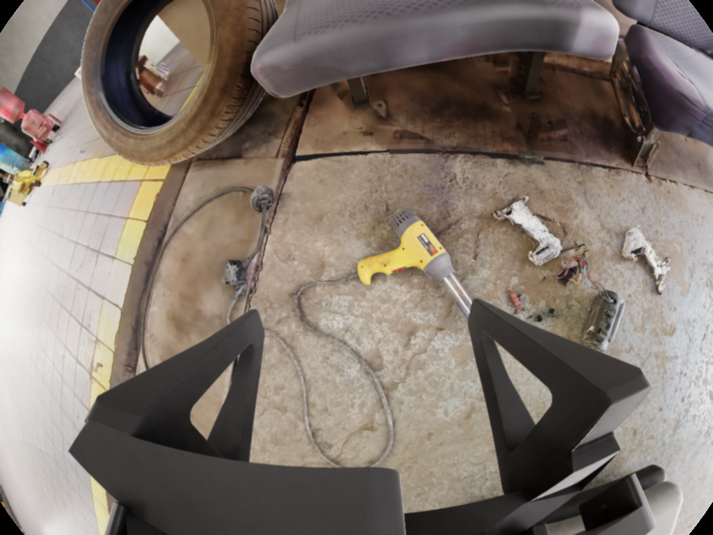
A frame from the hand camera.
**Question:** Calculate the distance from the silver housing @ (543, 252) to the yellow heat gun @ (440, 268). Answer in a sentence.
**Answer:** Measured point to point, the silver housing @ (543, 252) and the yellow heat gun @ (440, 268) are 23.6 cm apart.

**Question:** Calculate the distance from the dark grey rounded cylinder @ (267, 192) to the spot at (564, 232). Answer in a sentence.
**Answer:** Measured point to point, the dark grey rounded cylinder @ (267, 192) and the spot at (564, 232) are 68.0 cm apart.

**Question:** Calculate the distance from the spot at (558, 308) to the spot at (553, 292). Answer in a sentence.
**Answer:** Measured point to point, the spot at (558, 308) and the spot at (553, 292) are 3.3 cm apart.

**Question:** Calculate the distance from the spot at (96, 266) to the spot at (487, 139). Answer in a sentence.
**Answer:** Measured point to point, the spot at (96, 266) and the spot at (487, 139) are 139.3 cm apart.

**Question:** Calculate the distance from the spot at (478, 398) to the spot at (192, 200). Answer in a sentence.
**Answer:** Measured point to point, the spot at (478, 398) and the spot at (192, 200) are 91.5 cm apart.

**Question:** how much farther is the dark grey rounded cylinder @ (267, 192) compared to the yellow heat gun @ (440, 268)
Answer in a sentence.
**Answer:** Taking the yellow heat gun @ (440, 268) as the reference, the dark grey rounded cylinder @ (267, 192) is farther away by 12.9 cm.

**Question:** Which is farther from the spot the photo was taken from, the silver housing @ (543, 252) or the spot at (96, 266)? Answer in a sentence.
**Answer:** Of the silver housing @ (543, 252) and the spot at (96, 266), the more distant from the viewpoint is the spot at (96, 266).

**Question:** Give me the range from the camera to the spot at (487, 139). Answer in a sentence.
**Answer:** From the lens, the spot at (487, 139) is about 62.1 cm away.

